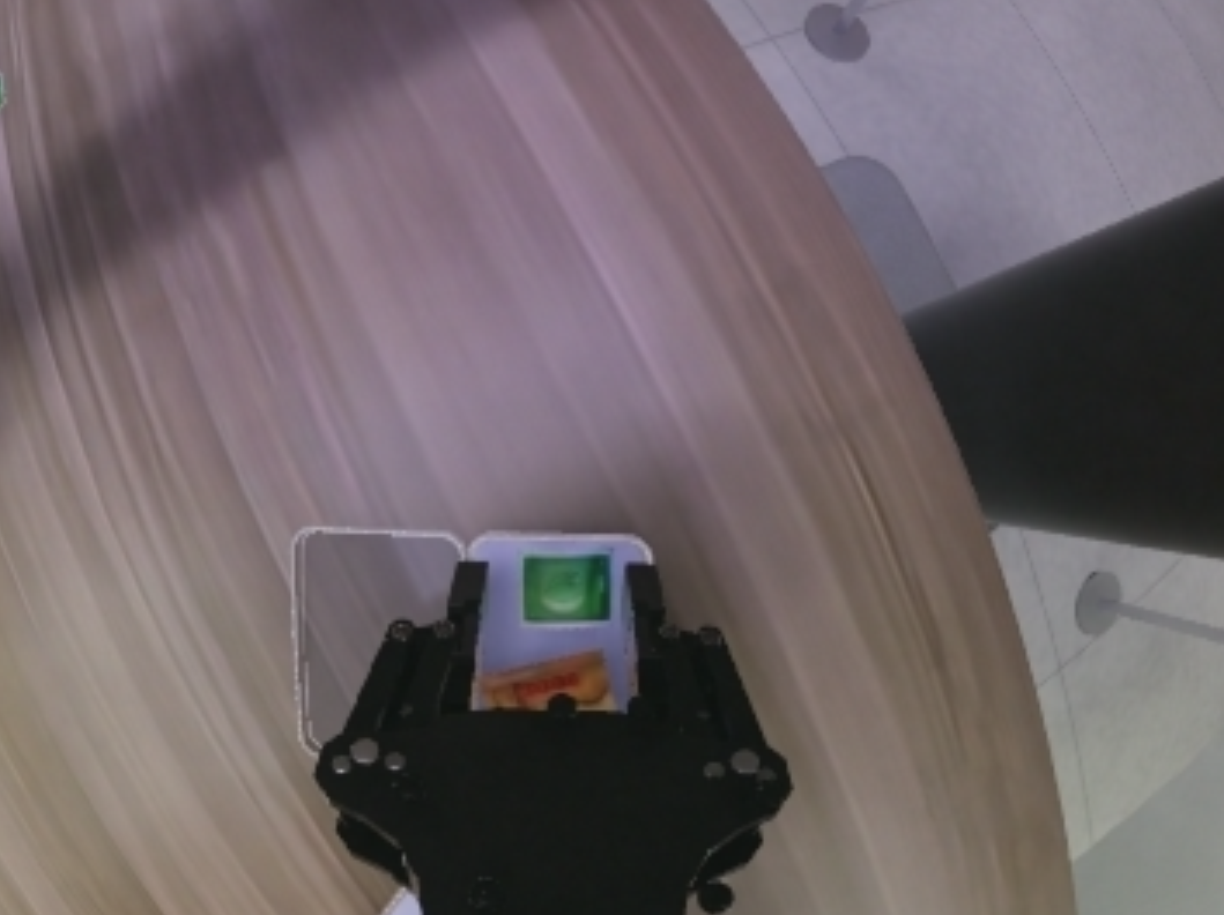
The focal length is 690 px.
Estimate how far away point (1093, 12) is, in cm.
96.0
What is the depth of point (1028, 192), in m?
0.953
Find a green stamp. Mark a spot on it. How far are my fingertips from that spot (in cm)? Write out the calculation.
Where the fingertips would meet: pixel (555, 584), depth ≈ 18.2 cm
Green stamp: pixel (546, 601), depth ≈ 20.8 cm
Forward = object depth - fingertip depth = 20.8 - 18.2 = 2.6 cm
Right of the fingertips ≈ -0.2 cm
Down from the fingertips ≈ 1.1 cm
Distance = √(forward² + right² + down²) = √(2.6² + (-0.2)² + 1.1²) = 2.8 cm
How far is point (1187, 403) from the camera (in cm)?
13.0
